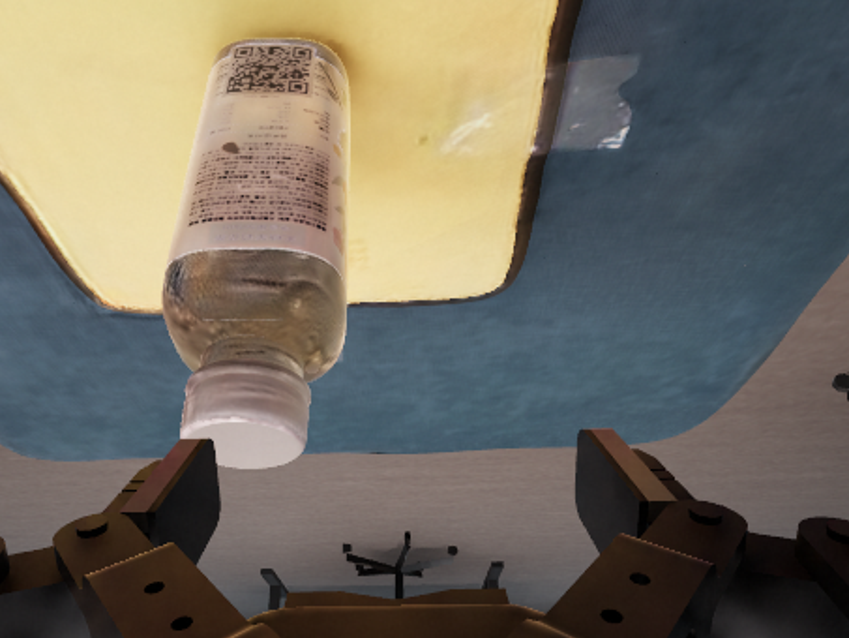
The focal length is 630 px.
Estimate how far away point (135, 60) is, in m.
0.28
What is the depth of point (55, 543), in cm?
10.1
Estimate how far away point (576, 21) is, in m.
0.27
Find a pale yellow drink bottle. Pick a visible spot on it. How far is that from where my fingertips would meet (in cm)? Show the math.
Where the fingertips would meet: pixel (395, 460), depth ≈ 15.5 cm
Pale yellow drink bottle: pixel (263, 96), depth ≈ 24.3 cm
Ahead = object depth − fingertip depth = 24.3 − 15.5 = 8.8 cm
Right of the fingertips ≈ -4.9 cm
Down from the fingertips ≈ -12.4 cm
Total distance = √(ahead² + right² + down²) = √(8.8² + (-4.9)² + (-12.4)²) = 16.0 cm
